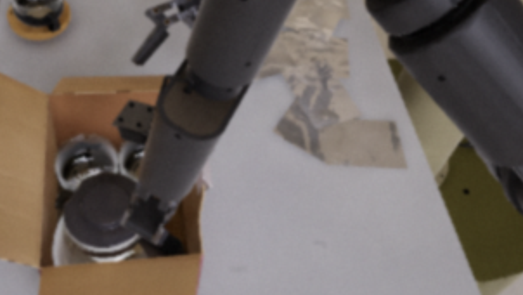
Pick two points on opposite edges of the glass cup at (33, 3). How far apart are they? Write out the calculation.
True size ≈ 7.2 cm
Opposite edges: (12, 3), (64, 3)
Size in pixels = 64 - 12 = 52 px
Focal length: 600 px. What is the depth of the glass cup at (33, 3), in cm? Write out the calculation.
Depth = focal length · true size / size in pixels = 600 · 7.2 / 52 = 83.1 cm
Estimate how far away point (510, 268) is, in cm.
113.7
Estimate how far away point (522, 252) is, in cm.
116.1
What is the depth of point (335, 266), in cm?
70.5
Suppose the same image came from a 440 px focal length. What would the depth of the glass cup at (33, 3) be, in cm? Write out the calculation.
Depth = focal length · true size / size in pixels = 440 · 7.2 / 52 = 60.9 cm
